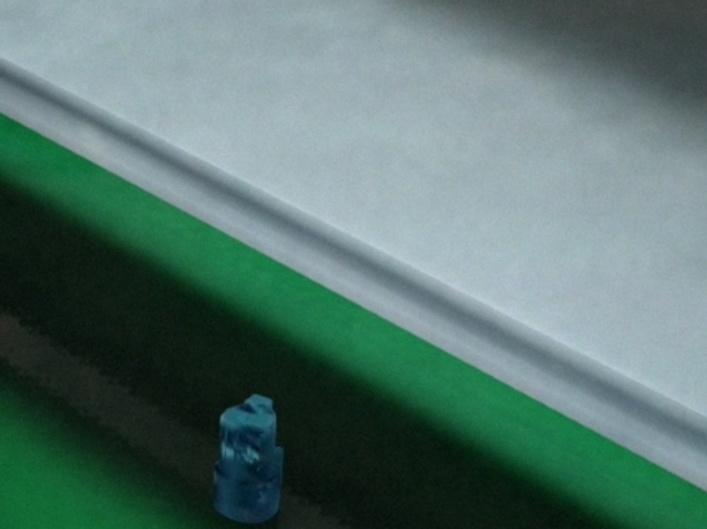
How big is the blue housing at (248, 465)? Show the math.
Actual size: about 8.5 cm
Edges: (245, 522), (252, 395)
Apparent size = sqrt((252 - 245)^2 + (522 - 395)^2) = 127 px
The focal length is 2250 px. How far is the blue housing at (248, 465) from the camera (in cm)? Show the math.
Depth = focal length * actual size / apparent size = 2250 * 8.5 / 127 = 150.6 cm
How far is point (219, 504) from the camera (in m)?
1.501
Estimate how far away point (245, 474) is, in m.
1.483
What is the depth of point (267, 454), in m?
1.479
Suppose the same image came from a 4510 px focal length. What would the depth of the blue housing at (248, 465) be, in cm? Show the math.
Depth = focal length * actual size / apparent size = 4510 * 8.5 / 127 = 301.9 cm
